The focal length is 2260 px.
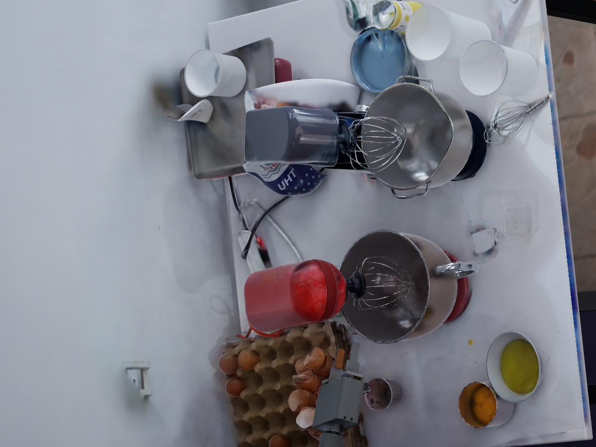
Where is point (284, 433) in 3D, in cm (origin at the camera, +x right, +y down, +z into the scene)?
(-2.8, 44.2, 475.5)

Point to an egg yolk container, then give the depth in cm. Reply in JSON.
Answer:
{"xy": [485, 410], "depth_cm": 452.7}

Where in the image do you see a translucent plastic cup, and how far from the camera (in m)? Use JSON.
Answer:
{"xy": [203, 82], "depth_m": 4.835}

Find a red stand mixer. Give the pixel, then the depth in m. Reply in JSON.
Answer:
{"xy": [286, 291], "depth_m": 4.374}

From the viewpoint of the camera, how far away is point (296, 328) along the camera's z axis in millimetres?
4783

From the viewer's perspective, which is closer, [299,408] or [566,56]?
[299,408]

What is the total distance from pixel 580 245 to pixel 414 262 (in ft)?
2.687

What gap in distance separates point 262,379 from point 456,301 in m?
0.501

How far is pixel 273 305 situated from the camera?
174.60 inches

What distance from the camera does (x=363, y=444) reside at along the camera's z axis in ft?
15.499

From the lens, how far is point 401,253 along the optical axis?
4611 mm

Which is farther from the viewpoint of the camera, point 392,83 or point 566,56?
point 566,56

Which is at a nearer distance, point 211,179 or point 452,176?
point 452,176

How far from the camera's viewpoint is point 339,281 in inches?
171.87

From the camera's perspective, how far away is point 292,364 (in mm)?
4757

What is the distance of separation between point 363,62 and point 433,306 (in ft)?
2.018

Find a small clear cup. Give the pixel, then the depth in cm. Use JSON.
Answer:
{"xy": [390, 397], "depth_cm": 468.9}

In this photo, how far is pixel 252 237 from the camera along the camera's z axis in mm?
4926

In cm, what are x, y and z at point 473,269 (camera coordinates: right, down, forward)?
(34.7, 9.1, 446.2)

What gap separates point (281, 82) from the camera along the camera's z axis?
186.42 inches

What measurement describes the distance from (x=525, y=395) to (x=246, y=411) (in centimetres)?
70.4
